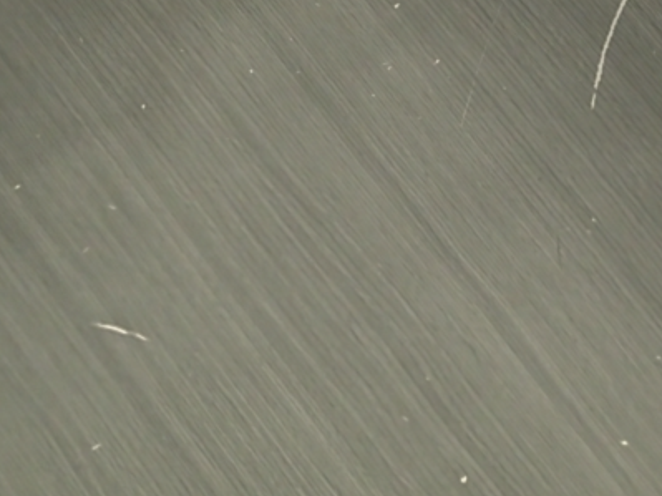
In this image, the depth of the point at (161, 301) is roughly 1.3 metres.
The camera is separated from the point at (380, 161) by 1.3 metres.
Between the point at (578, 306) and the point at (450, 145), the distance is 0.1 metres.
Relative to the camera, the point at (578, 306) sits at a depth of 1.3 metres.
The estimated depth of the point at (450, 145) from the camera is 1.3 metres.
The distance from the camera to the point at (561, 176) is 1.3 metres.
